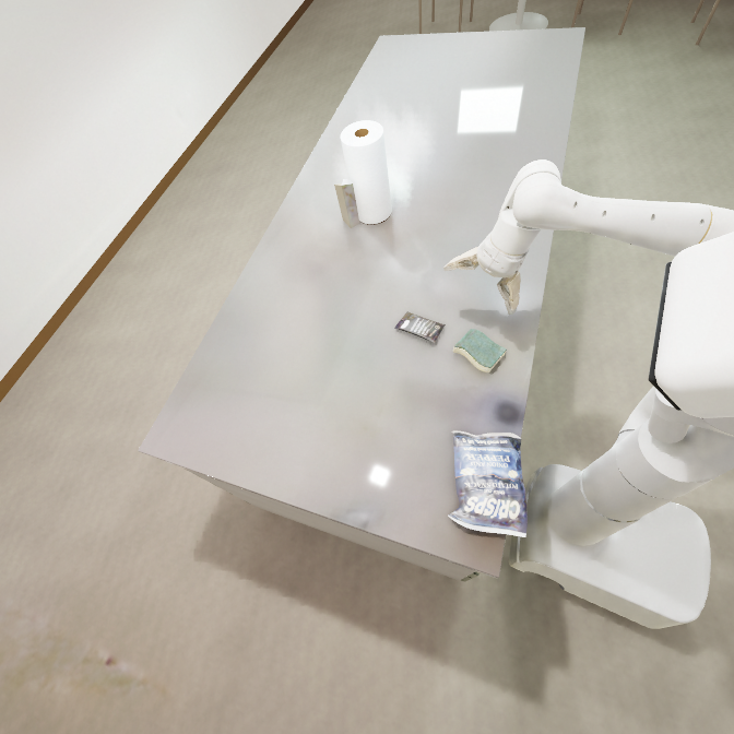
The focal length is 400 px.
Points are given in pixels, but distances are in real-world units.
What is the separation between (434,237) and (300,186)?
1.888 ft

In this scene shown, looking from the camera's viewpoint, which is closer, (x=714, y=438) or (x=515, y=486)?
(x=714, y=438)

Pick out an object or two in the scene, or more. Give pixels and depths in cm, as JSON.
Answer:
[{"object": "blue potato chips bag", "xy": [488, 490], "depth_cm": 85.1}, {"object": "snack bar", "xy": [406, 323], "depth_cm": 111.4}]

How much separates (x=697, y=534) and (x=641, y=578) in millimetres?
229

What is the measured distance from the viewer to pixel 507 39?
5.928ft

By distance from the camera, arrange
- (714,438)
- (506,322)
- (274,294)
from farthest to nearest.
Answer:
1. (274,294)
2. (506,322)
3. (714,438)

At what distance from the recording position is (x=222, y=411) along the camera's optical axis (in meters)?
1.068

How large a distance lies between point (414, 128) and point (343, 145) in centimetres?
59.7

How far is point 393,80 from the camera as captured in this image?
1.776 meters

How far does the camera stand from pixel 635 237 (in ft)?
2.355

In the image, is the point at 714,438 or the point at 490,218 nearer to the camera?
the point at 714,438

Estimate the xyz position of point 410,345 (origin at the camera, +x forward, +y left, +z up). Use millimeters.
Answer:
(1095, -114, 57)

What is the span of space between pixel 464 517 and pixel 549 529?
653 millimetres

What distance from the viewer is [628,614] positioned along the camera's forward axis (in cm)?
134.8

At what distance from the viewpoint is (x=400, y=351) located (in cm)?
109.1

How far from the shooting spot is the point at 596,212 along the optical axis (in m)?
0.697

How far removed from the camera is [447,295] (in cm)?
116.2

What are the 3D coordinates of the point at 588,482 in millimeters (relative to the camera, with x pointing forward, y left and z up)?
(1018, -540, -283)
